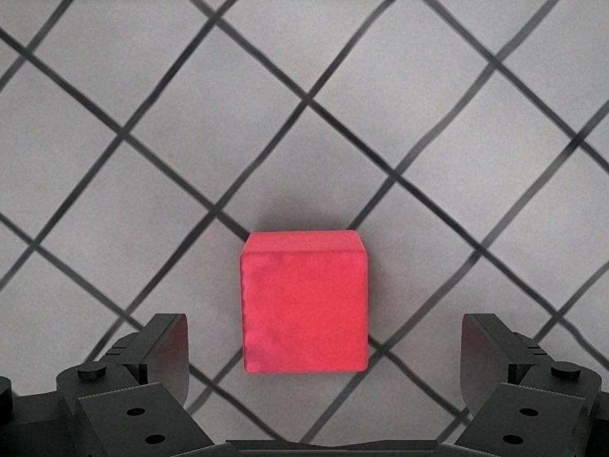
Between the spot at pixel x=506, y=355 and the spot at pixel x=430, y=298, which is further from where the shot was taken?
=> The spot at pixel x=430, y=298.
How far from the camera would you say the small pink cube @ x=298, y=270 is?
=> Approx. 17.9 cm.
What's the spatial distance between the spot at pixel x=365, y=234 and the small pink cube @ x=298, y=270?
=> Approx. 4.3 cm.
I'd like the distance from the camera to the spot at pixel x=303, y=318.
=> Approx. 18.2 cm.
